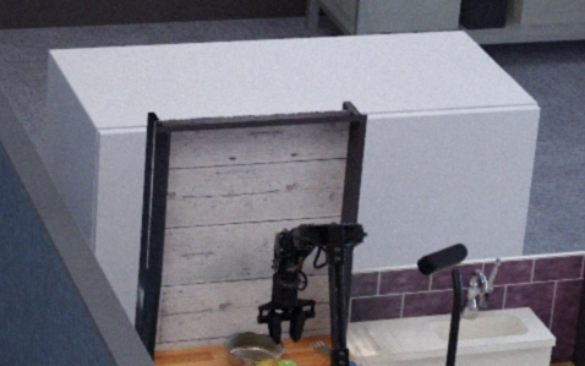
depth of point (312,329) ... 4.18 metres
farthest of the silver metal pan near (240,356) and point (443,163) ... point (443,163)
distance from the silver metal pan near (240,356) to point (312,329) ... 0.15 metres
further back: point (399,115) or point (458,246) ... point (399,115)
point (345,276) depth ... 4.10 metres
